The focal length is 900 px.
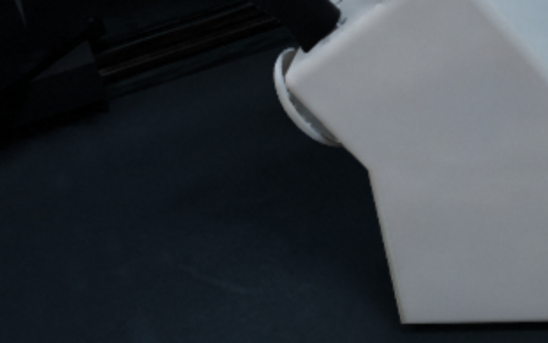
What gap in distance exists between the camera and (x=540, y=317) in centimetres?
29.2

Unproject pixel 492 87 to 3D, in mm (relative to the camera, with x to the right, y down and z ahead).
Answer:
(61, -24, 249)

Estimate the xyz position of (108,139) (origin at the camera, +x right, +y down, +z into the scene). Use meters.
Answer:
(-0.082, -0.017, 0.480)

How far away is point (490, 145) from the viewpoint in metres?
0.260

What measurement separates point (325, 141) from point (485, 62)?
0.060 m

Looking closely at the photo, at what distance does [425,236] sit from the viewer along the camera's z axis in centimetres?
28.5

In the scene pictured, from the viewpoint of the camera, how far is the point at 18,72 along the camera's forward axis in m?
0.479

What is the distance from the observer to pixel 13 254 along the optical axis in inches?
16.29

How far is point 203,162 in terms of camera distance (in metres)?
0.440

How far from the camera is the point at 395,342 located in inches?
12.32

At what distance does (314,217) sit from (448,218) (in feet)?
0.362

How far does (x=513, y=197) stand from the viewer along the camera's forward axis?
0.880 ft

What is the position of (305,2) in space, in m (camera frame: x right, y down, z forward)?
(0.009, -0.048, 0.256)

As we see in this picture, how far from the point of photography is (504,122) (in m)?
0.254

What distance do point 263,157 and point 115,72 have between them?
143mm
